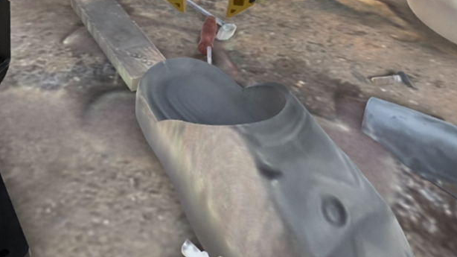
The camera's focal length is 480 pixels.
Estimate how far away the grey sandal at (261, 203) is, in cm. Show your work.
Physical size ≈ 11.5 cm
Opposite edges: (199, 242), (344, 152)
Apparent size = √((344 - 199)² + (242 - 152)²) = 171 px
Depth = focal length × physical size / apparent size = 480 × 11.5 / 171 = 32.3 cm
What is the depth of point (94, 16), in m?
0.565
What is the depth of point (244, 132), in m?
0.304
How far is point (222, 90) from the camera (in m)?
0.424
